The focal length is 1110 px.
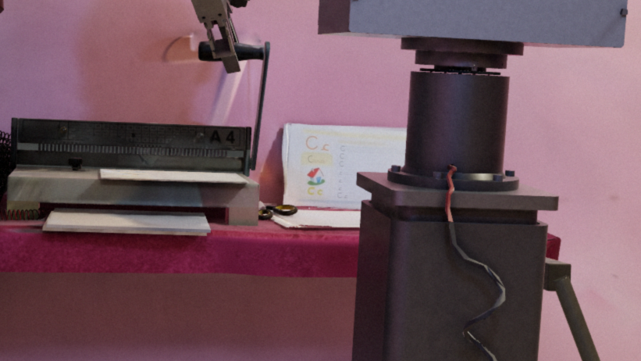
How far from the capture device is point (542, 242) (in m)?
1.098

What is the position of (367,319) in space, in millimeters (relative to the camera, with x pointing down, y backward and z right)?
(145, -1160, 49)

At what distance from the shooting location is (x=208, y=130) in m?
1.759

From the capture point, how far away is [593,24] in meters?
1.078

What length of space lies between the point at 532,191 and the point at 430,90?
0.477 feet

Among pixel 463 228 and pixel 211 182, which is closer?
pixel 463 228

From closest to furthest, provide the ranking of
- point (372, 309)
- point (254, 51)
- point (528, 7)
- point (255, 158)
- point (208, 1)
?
point (528, 7) < point (372, 309) < point (208, 1) < point (254, 51) < point (255, 158)

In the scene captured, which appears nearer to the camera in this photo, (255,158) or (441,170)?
(441,170)

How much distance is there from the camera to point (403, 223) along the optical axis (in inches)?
42.13

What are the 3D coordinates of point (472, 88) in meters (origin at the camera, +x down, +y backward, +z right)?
(-0.090, -1.096, 0.150)

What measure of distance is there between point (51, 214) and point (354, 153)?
1.815 ft

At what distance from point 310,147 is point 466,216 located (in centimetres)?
81.1

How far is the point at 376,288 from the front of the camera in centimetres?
112.6

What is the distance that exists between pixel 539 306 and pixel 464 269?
0.088 m

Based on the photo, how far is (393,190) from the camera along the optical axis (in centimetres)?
106.3

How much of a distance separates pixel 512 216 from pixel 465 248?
0.192 feet

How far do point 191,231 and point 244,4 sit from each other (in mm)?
330

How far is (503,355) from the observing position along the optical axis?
1102mm

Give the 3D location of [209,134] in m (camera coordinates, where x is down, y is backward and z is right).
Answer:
(-0.074, -1.760, -0.177)

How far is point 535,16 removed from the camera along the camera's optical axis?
1066 millimetres

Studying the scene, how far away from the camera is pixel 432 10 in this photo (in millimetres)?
1047

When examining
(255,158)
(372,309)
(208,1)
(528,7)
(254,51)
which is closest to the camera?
(528,7)

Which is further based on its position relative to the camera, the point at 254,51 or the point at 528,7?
the point at 254,51
